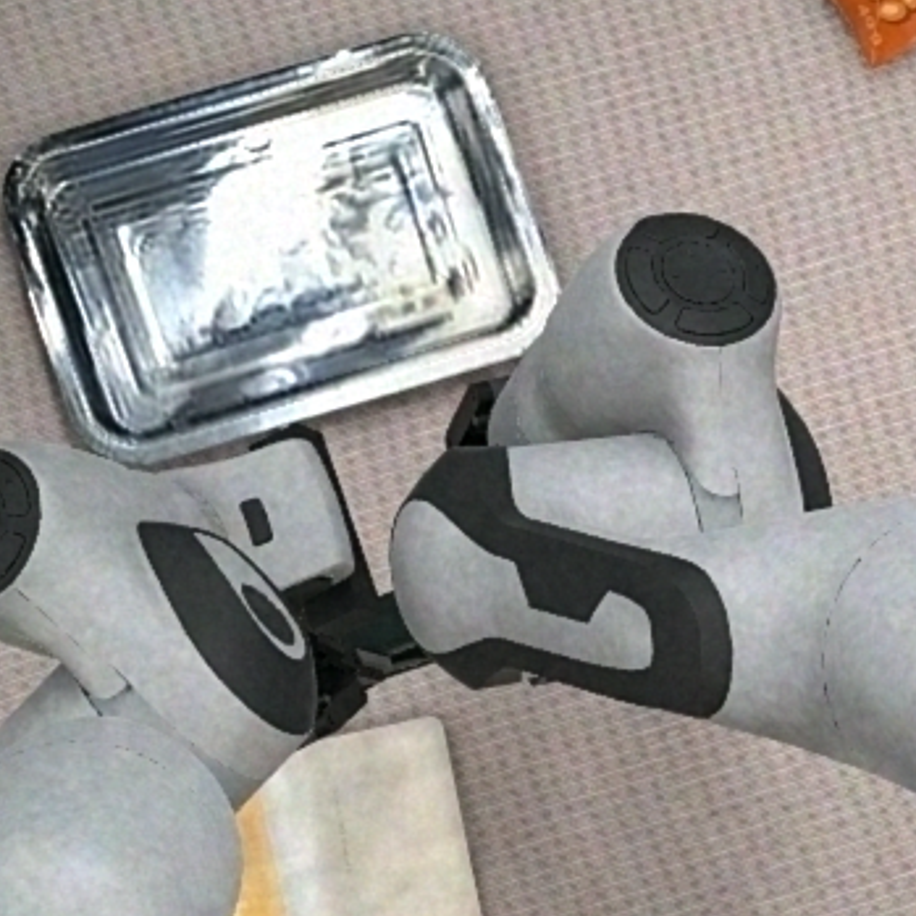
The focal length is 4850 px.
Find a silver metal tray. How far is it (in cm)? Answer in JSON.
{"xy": [179, 284], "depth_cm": 247.4}
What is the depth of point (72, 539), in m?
1.975
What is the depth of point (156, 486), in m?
2.080
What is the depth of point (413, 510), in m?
1.991
